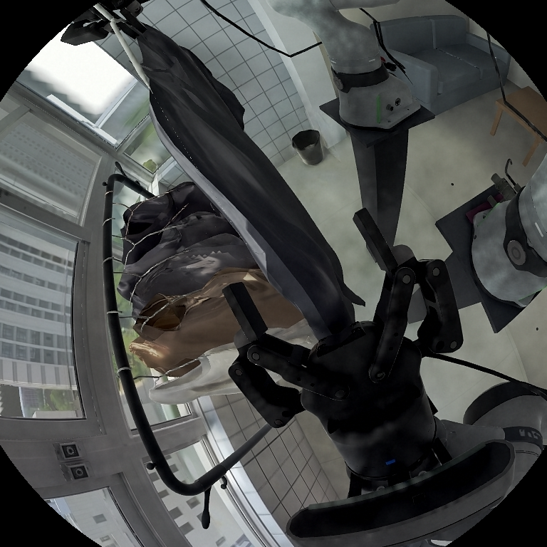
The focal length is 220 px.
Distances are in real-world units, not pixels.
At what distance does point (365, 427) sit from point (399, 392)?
30 mm

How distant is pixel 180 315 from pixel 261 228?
359 millimetres

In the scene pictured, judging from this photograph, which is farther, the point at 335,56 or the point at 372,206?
the point at 372,206

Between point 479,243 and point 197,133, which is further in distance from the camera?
point 479,243

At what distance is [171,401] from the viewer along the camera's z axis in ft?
1.67

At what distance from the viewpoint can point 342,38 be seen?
0.22 meters

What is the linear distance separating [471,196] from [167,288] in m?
2.02

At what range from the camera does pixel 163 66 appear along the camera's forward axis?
10.2cm

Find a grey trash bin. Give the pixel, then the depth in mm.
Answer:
[315,154], 1683 mm

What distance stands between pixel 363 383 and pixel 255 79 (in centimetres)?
180.0

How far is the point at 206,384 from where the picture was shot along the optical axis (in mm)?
535

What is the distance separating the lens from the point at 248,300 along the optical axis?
0.485ft

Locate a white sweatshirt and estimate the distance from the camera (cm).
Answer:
[190, 389], 51.4 cm

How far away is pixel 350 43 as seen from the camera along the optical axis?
0.23m

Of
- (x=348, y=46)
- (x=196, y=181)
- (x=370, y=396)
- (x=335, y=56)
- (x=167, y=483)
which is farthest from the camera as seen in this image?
(x=335, y=56)

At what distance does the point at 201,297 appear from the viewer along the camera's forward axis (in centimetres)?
40.4

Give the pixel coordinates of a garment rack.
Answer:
(165,470)

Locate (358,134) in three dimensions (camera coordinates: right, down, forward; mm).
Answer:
(201, -330, 428)

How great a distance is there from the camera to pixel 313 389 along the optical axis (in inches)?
4.59

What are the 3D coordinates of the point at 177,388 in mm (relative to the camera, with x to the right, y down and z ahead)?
(-223, 268, 437)
